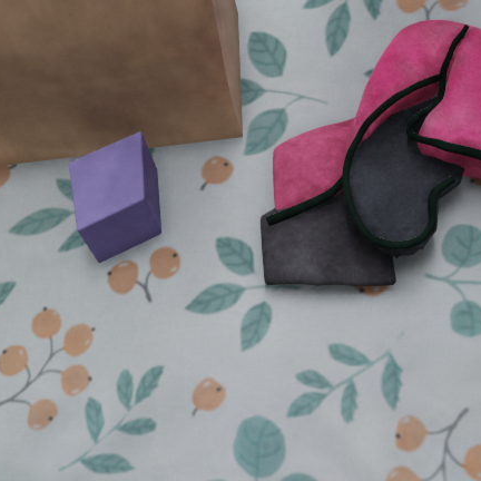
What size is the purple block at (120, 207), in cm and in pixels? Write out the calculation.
True span ~ 6.8 cm
Opposite edges: (96, 150), (137, 244)
Span in pixels = sqrt((137 - 96)**2 + (244 - 150)**2) = 103 px
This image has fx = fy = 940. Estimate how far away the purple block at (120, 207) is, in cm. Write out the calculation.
Depth = focal length * true span / span in pixels = 940 * 6.8 / 103 = 62.1 cm
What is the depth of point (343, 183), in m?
0.58
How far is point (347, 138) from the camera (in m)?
0.61
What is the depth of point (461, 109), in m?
0.56
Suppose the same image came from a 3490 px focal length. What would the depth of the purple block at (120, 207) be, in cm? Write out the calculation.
Depth = focal length * true span / span in pixels = 3490 * 6.8 / 103 = 230.4 cm
